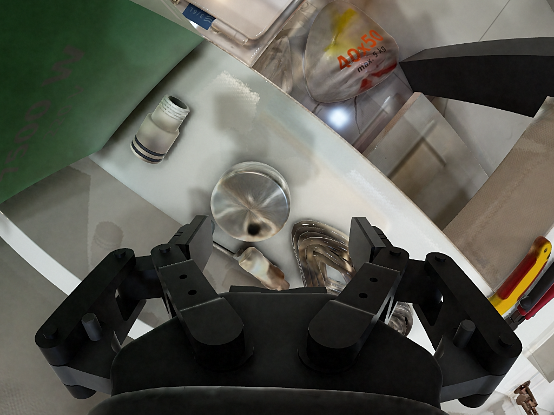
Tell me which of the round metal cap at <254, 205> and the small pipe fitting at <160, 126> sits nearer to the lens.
The small pipe fitting is nearer.
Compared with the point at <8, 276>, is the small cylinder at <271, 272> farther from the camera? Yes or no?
Yes.
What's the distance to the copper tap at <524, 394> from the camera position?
I'd estimate 36.7 centimeters.
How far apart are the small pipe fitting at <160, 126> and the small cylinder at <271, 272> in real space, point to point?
It comes to 13.6 centimeters.
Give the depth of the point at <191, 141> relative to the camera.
The depth is 19.2 centimeters.
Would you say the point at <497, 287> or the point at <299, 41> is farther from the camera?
The point at <299, 41>, it's more distant.
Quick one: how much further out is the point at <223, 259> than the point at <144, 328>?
Roughly 8.7 centimeters.
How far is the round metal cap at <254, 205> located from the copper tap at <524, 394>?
~75.5 centimeters
